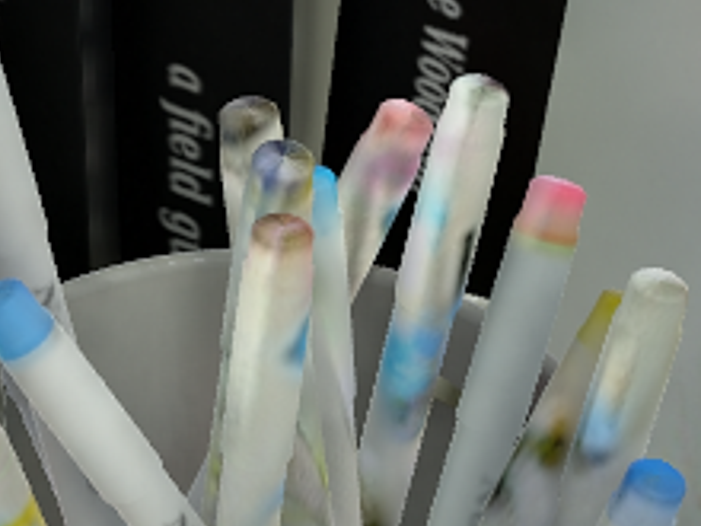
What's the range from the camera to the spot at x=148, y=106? 0.472 meters
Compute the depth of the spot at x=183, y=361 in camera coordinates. 0.464 meters
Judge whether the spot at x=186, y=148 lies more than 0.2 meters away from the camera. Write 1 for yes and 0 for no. 1
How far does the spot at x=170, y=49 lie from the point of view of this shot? 0.462 meters
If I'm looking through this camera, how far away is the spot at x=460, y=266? 0.438 meters
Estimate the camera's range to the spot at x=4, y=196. 0.413 meters
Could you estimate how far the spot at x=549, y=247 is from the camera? 0.433 meters
